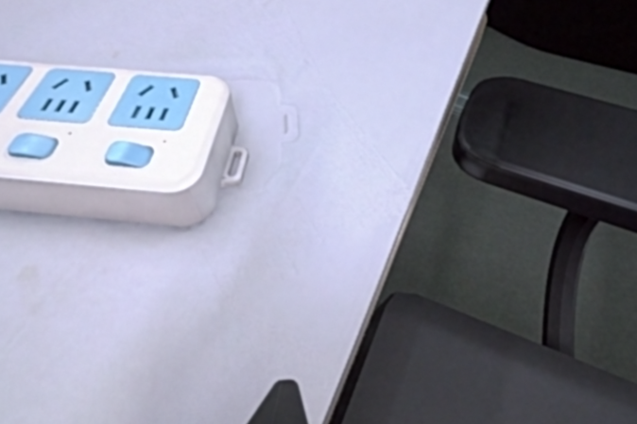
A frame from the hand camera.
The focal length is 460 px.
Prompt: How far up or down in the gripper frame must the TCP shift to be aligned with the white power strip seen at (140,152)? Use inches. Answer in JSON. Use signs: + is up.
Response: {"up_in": 1.1}

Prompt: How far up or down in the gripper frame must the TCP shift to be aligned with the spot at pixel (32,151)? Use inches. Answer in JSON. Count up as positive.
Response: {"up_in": 1.2}

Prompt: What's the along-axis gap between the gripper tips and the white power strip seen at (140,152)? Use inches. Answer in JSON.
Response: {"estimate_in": 4.0}

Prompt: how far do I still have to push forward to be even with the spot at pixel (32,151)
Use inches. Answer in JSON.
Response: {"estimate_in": 3.9}

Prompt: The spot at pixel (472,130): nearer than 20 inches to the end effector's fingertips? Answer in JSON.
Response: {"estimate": true}

